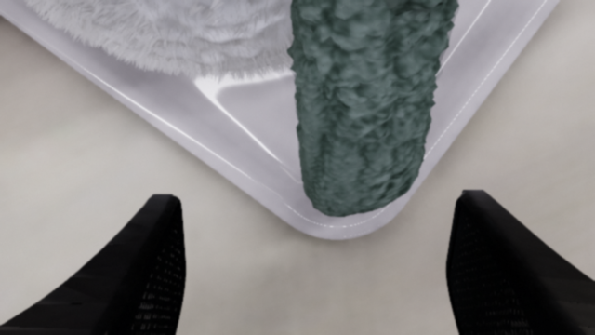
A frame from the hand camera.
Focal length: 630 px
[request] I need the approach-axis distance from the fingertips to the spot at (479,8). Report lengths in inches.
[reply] Approximately 5 inches
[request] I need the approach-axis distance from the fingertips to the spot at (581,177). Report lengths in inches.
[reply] Approximately 4 inches
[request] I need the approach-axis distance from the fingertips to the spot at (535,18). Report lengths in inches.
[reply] Approximately 5 inches
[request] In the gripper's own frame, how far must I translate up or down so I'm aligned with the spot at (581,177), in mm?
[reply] Down 54 millimeters
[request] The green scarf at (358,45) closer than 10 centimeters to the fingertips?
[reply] Yes
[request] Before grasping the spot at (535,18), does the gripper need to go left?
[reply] No
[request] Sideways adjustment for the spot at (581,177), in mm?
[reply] Right 112 millimeters
